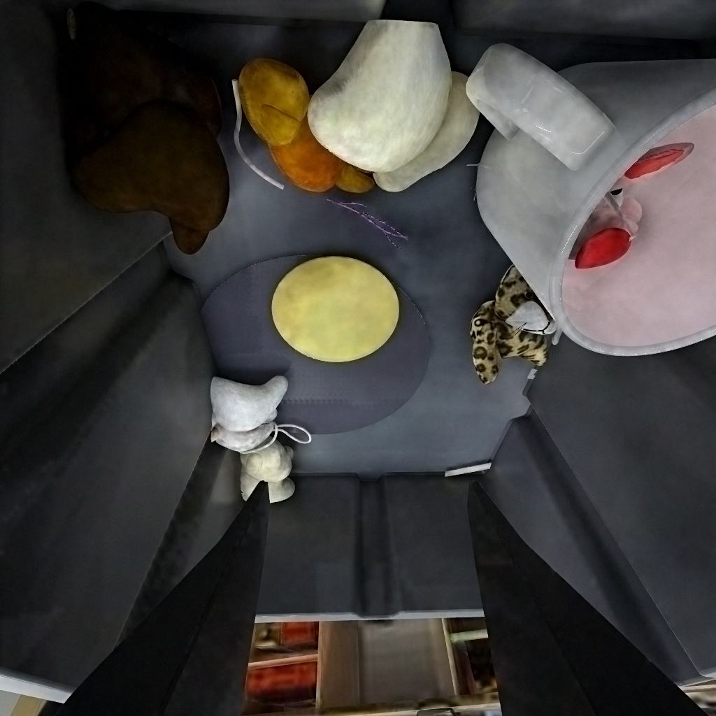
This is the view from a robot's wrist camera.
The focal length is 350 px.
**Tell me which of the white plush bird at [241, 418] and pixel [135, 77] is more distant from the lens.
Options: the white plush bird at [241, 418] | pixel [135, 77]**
the white plush bird at [241, 418]

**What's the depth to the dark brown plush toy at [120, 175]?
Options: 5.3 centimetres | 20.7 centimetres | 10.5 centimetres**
10.5 centimetres

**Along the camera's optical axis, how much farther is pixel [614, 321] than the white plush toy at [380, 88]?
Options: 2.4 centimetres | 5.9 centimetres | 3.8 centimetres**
2.4 centimetres

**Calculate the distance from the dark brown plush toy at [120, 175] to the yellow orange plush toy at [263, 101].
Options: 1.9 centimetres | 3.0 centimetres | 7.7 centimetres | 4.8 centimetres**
4.8 centimetres

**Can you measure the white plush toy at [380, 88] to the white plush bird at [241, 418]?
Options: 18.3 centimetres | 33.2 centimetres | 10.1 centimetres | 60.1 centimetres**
18.3 centimetres

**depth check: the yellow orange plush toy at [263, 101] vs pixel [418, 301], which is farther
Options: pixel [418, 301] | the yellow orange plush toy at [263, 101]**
pixel [418, 301]

